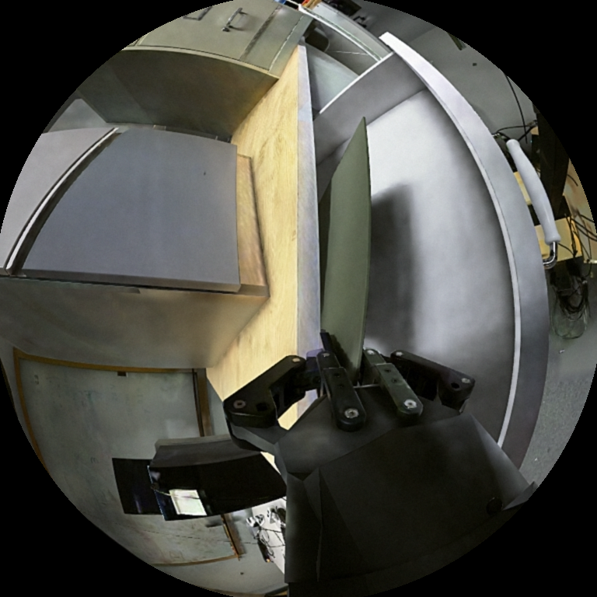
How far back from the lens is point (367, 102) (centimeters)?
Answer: 24.1cm
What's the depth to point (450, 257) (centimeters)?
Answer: 19.7cm
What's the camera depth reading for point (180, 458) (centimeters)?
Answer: 41.7cm
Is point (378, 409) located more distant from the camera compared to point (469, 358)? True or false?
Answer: false
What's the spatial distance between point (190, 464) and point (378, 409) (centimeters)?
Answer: 56.2cm
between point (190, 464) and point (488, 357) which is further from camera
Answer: point (190, 464)
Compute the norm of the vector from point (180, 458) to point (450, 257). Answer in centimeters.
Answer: 75.8cm
